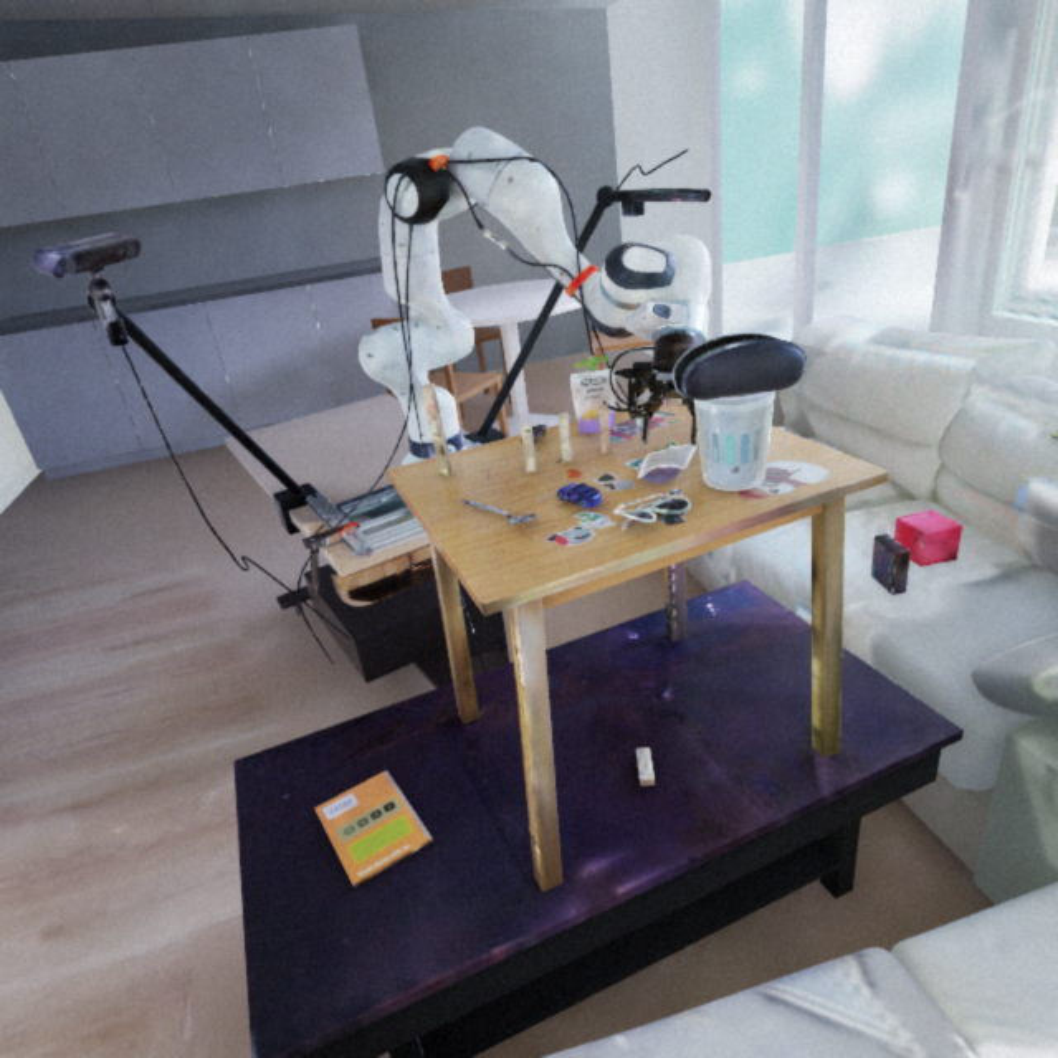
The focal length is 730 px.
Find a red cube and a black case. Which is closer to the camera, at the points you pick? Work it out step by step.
Red cube: pixel (928, 549), depth ≈ 181.8 cm
Black case: pixel (701, 372), depth ≈ 91.0 cm
Compare the depths: 91.0 < 181.8
Closer to the camera: black case
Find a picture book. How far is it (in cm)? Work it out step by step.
Pixel: (357, 837)
Edge pixels: (334, 848), (411, 805)
Apparent size = sqrt((411 - 334)^2 + (848 - 805)^2) = 88 px
Actual size ≈ 14.1 cm
Distance = focal length * actual size / apparent size = 730 * 14.1 / 88 = 117.0 cm
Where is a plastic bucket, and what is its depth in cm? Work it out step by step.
Pixel: (724, 442)
Edge pixels: (699, 447), (770, 439)
Apparent size = sqrt((770 - 699)^2 + (447 - 439)^2) = 71 px
Actual size ≈ 9.4 cm
Distance = focal length * actual size / apparent size = 730 * 9.4 / 71 = 96.6 cm
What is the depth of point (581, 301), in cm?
128.5
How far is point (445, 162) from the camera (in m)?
1.194
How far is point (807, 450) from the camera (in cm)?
111.7
